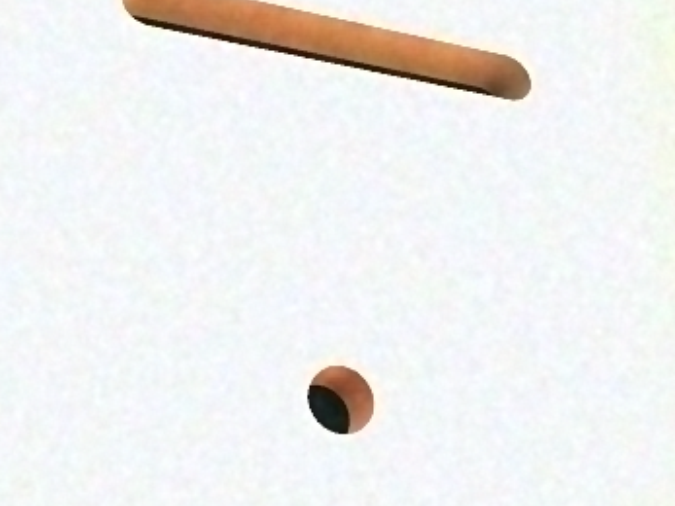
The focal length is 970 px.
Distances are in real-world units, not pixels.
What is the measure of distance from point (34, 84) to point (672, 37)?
0.340ft

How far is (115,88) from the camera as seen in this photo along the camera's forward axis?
124 mm

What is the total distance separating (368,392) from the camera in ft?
0.395

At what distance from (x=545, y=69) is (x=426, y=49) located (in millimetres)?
19

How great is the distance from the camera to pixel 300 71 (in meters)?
0.136

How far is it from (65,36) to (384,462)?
0.067 meters

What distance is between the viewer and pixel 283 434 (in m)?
0.113

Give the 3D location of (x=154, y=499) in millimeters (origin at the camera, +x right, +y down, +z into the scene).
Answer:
(-20, 27, 104)

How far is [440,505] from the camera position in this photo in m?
0.117

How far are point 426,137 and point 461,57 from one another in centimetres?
1.9

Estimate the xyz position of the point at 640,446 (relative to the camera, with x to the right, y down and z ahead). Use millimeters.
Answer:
(41, 26, 131)

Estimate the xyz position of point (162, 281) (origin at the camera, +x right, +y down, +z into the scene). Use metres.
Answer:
(-0.021, 0.003, 0.115)

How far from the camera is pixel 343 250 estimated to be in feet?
0.415

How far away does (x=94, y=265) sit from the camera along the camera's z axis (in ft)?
0.371

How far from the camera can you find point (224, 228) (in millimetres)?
121

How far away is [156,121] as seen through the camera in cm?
12.4
